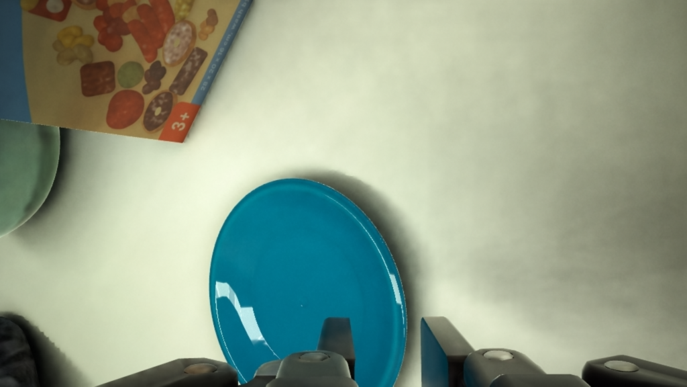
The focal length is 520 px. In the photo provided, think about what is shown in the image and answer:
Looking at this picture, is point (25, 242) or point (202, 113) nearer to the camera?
point (202, 113)

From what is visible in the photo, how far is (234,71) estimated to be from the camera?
0.24 metres

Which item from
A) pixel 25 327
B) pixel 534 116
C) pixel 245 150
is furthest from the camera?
pixel 25 327

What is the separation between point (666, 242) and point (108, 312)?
0.896 ft

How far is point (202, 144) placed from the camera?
25.5cm

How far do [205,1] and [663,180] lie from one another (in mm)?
184

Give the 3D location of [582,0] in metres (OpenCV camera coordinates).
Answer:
(0.074, -0.060, 0.162)

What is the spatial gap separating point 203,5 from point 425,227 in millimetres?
132

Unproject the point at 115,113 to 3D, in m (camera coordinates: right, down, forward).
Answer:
(-0.098, -0.034, 0.224)

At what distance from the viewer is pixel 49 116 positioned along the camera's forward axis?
20.5 centimetres

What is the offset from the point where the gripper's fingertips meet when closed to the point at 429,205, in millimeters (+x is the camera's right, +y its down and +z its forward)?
(20, -37, 54)

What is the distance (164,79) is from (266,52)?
4.7 centimetres

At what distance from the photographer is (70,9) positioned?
0.19 meters

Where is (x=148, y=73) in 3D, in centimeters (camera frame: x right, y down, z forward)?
(-8.4, -5.1, 22.4)

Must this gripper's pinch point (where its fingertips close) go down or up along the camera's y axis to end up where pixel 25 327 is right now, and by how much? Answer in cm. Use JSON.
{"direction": "down", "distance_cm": 4.7}

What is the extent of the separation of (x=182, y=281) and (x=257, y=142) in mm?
83

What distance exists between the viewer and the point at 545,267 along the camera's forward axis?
0.17 metres

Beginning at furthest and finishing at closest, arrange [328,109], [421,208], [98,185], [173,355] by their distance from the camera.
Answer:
[98,185]
[173,355]
[328,109]
[421,208]

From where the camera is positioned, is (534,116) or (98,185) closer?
(534,116)

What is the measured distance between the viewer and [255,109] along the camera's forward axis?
0.776ft

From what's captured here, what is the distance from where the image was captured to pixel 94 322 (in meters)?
0.30

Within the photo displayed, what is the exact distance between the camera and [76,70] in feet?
0.66

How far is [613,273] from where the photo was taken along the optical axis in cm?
15.5

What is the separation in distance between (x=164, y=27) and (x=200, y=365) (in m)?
0.17

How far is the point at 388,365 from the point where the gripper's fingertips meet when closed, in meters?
0.05

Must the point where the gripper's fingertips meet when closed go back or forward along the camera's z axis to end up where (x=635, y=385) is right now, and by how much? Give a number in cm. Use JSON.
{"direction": "back", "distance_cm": 5.7}

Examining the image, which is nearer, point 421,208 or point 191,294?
point 421,208
